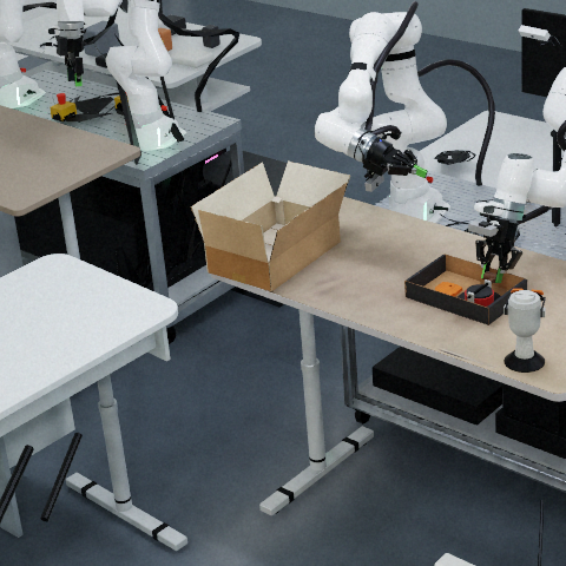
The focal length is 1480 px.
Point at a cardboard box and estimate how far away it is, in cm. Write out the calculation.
Pixel: (260, 250)
Edges: (206, 264), (350, 174)
Size in the image = √((350 - 206)² + (264 - 174)²) = 170 px
True size ≈ 52.0 cm
Depth = focal length × true size / size in the image = 1480 × 52.0 / 170 = 452.7 cm
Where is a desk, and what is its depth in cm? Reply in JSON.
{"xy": [26, 172], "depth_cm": 526.2}
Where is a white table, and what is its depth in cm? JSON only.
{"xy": [77, 323], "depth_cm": 432.8}
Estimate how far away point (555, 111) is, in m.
4.099
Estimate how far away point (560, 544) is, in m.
4.549
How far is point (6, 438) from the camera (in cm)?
474.9
